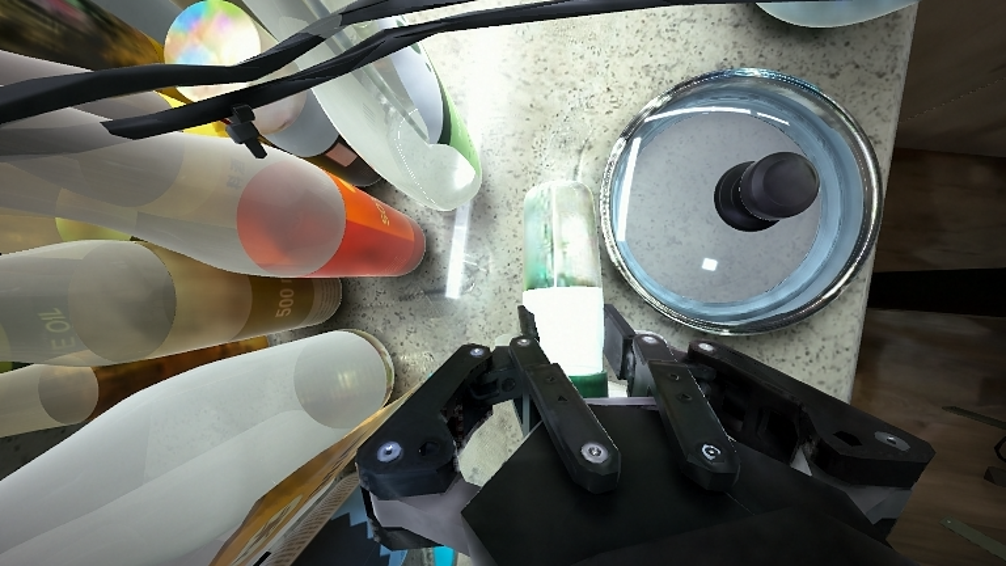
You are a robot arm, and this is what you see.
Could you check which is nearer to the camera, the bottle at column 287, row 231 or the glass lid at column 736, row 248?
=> bottle
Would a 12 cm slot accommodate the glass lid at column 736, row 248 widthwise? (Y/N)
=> N
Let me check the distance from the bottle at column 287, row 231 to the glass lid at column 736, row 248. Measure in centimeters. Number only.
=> 27
